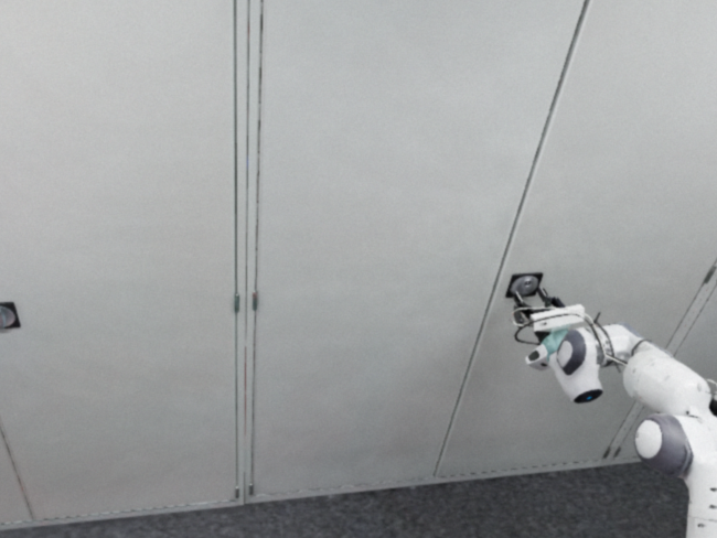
Report the point-to-point distance between the cabinet door at pixel [410, 151] and the point at [239, 355]. Report lengths in cm. about 75 centimeters
How far would I have to move to get from the point at [151, 437] to the point at [261, 420] in a straight line? Report lengths in cm. about 32 centimeters
Estimate the camera's range to the point at [261, 420]. Report lengths in cm. about 233 centimeters
How far away from the viewer does the cabinet door at pixel [410, 151] sit? Report lengths in cm. about 171 centimeters
Distance of the point at [417, 211] from the lens? Report lengths in cm. about 184 centimeters
